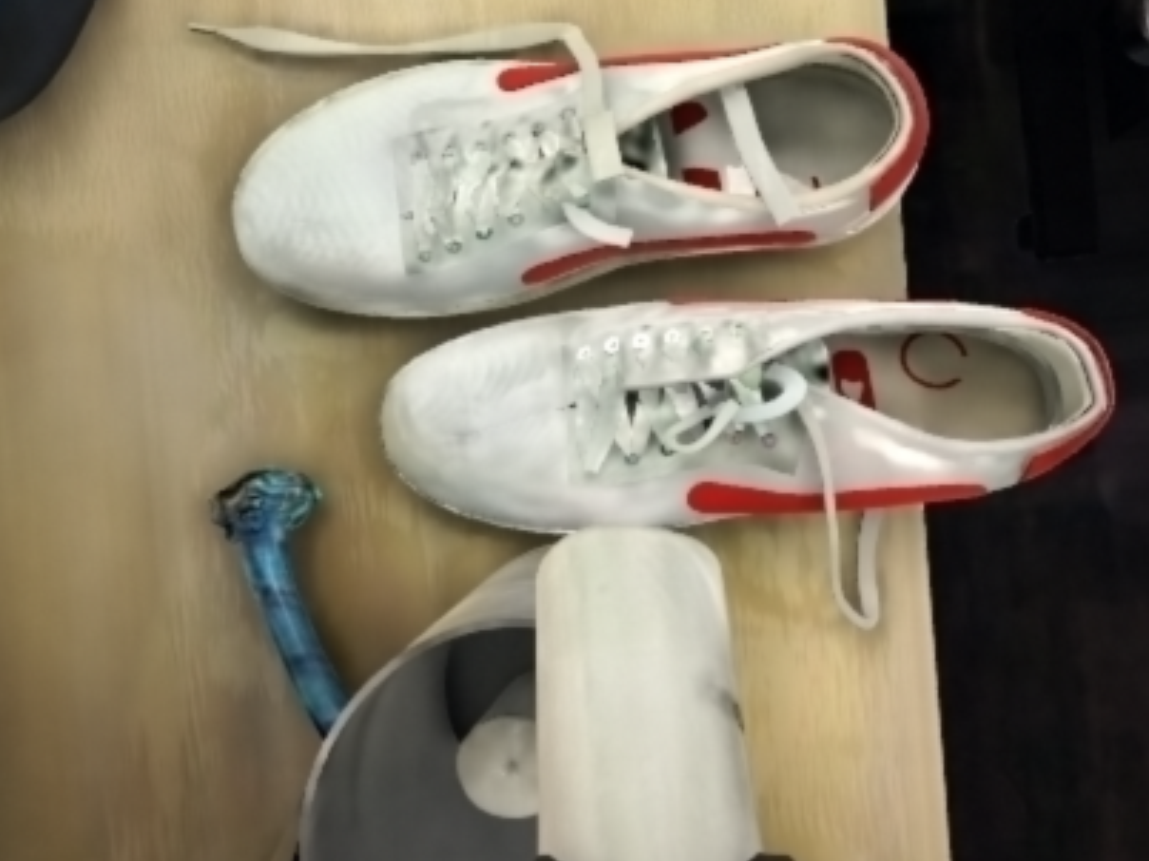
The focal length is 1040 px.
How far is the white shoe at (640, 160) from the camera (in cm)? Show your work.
Actual span ≈ 22.9 cm
Opposite edges: (234, 219), (929, 119)
Span in pixels = √((929 − 234)² + (219 − 119)²) = 702 px
Depth = focal length × actual span ÷ span in pixels = 1040 × 22.9 ÷ 702 = 33.9 cm
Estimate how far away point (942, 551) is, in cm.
125.7
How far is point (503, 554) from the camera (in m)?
0.389
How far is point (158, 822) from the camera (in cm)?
38.8
